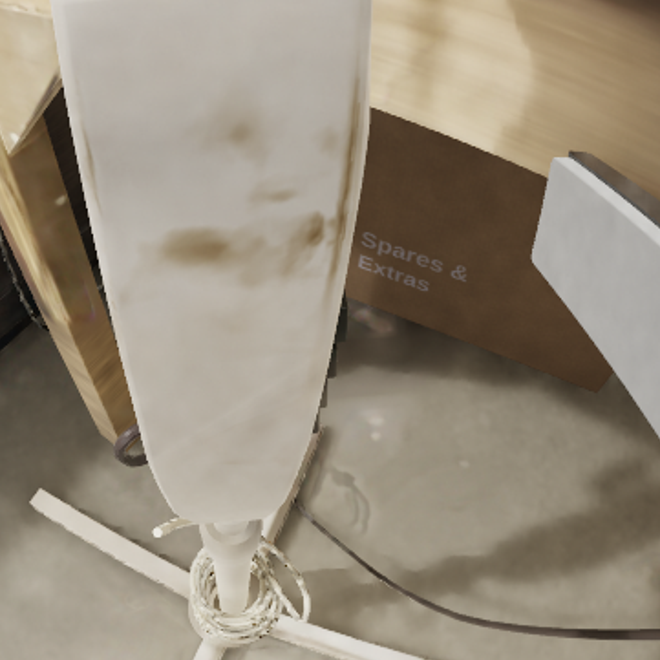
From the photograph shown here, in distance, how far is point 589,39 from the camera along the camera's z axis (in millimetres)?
157

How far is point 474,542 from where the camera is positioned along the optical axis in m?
0.82

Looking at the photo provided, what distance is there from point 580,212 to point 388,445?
845 mm

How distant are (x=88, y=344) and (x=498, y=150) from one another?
540 mm

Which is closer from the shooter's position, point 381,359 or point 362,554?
point 362,554

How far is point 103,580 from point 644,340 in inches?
32.65

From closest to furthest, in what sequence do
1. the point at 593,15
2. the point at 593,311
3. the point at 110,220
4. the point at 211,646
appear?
the point at 593,311, the point at 110,220, the point at 593,15, the point at 211,646

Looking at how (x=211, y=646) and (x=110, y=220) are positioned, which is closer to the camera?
(x=110, y=220)

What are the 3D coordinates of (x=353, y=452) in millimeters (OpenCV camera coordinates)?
(38, 179, 891)

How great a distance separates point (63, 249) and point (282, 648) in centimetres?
56.2

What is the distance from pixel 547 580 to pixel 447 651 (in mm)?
177

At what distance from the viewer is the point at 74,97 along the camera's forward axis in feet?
0.29

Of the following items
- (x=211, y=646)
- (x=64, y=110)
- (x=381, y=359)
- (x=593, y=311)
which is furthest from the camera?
(x=381, y=359)

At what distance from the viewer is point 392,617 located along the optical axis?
0.76 metres

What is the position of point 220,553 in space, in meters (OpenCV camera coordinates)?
(-0.066, 0.146, 0.376)

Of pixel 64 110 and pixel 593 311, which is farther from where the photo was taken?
pixel 64 110

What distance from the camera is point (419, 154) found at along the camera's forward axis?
764 mm

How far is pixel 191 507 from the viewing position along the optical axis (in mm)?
260

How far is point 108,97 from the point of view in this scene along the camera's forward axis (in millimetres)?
91

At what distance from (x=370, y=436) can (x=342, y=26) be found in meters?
0.84

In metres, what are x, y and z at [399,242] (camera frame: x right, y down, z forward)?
(0.105, -0.128, 0.901)

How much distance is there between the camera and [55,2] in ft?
0.25

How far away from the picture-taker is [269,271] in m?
0.14
